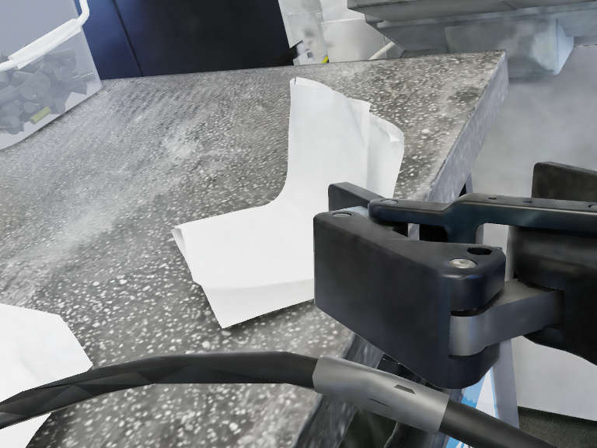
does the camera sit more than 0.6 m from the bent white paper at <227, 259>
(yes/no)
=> No.
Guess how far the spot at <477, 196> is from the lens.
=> 0.176 m.
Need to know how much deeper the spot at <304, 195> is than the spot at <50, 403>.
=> 0.209 m.
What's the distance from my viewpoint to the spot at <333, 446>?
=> 0.262 m.
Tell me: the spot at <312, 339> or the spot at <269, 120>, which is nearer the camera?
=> The spot at <312, 339>.
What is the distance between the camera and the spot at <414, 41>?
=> 0.782 m.
